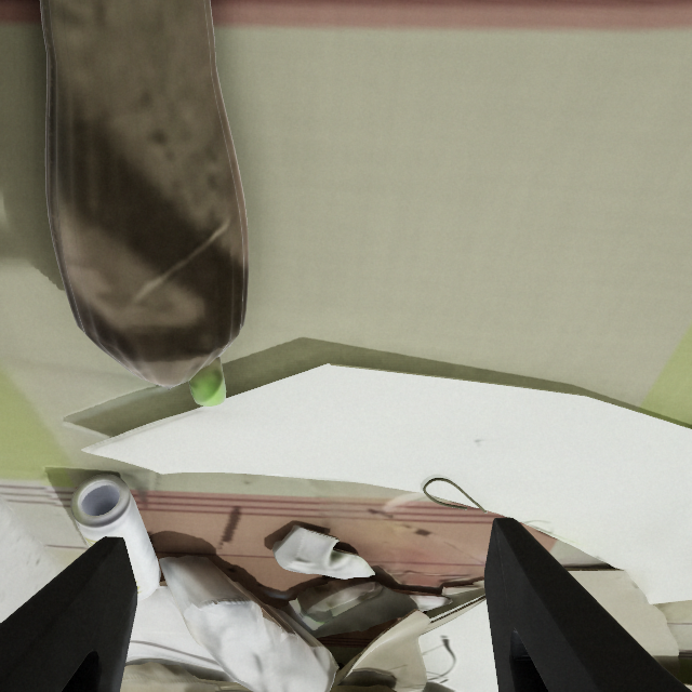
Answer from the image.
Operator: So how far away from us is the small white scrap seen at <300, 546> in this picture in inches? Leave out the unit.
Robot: 8.9
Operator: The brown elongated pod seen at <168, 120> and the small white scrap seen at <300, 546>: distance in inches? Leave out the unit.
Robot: 6.8
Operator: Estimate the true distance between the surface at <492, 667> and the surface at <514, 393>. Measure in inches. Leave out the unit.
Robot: 8.3
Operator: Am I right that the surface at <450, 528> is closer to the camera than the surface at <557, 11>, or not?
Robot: No
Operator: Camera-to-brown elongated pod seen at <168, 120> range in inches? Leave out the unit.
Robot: 3.6
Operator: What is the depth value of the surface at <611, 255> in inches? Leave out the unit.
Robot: 5.1
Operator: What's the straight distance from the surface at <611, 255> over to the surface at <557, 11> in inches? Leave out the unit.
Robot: 2.1
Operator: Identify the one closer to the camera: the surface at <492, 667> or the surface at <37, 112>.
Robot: surface at <37, 112>
